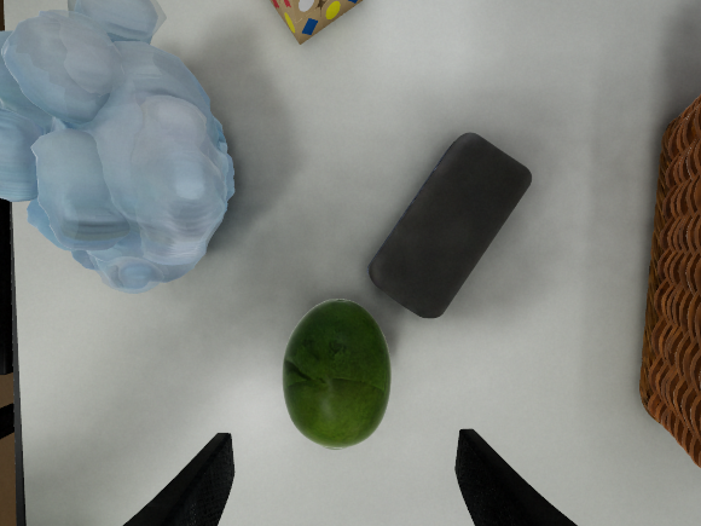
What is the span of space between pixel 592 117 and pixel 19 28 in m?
0.302

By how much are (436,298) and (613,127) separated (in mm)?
178

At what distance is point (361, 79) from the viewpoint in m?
0.202

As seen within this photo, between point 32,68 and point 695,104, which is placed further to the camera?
point 695,104

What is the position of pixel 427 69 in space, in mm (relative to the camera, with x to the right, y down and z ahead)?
(53, -134, 204)

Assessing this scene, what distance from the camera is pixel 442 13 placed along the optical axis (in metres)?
0.204

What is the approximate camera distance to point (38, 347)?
0.643 ft

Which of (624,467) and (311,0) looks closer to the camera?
(311,0)

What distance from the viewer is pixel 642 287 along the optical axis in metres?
0.211

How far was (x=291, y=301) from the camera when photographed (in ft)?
0.663

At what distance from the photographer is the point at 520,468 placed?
210 millimetres

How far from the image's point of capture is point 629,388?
0.212m

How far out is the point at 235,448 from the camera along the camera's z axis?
202 millimetres

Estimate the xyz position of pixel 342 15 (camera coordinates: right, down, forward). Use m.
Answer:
(-0.006, -0.170, 0.201)

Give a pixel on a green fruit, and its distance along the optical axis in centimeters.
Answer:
(337, 393), 14.0 centimeters

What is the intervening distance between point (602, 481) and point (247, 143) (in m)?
0.355

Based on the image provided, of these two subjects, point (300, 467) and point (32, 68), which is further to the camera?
point (300, 467)

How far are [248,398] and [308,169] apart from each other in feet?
0.553
